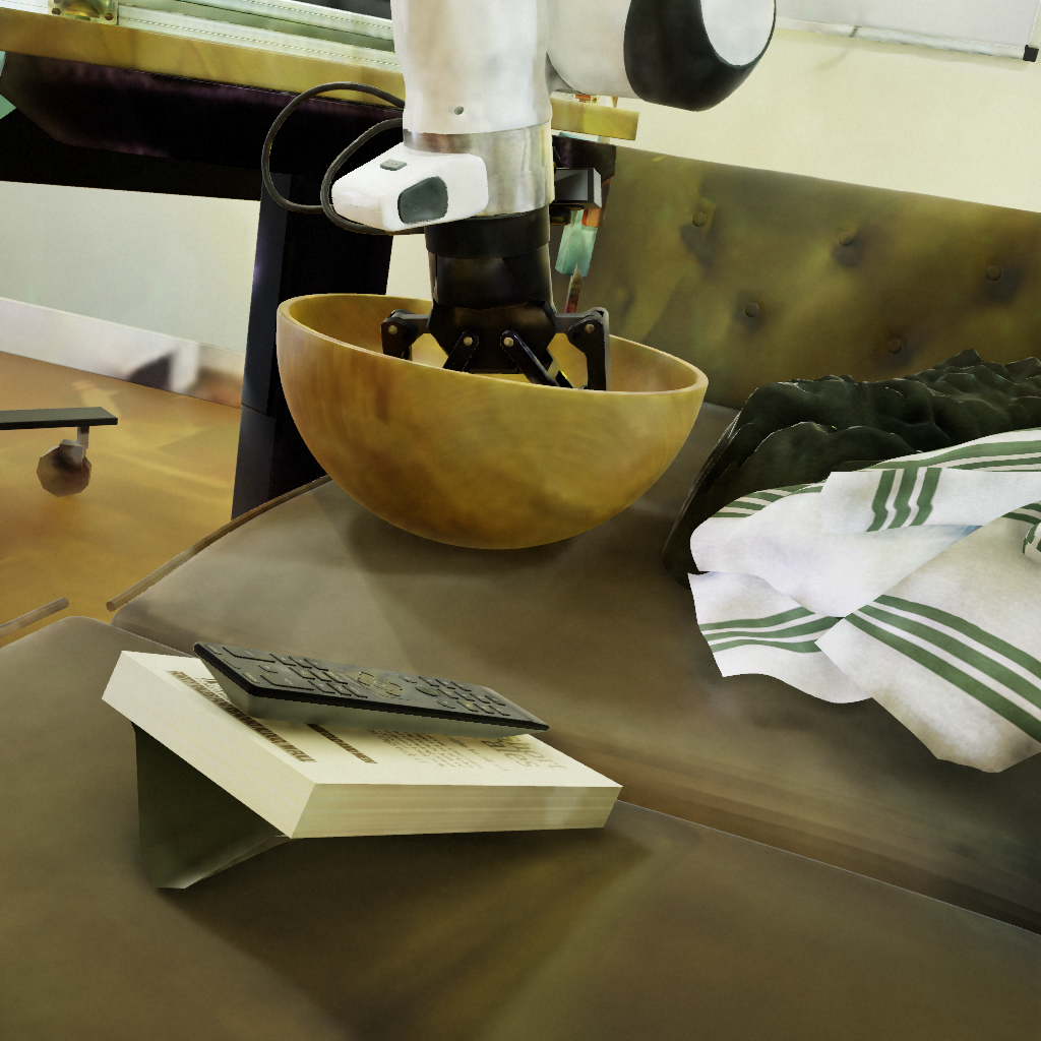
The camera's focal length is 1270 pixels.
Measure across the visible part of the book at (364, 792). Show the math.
Actual span ≈ 20.9 cm
Edges: (137, 768), (607, 818)
Span in the image = √((607 - 137)² + (818 - 768)²) = 473 px
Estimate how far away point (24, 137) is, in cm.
125.4
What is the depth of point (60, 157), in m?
1.283
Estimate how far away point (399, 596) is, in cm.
75.7
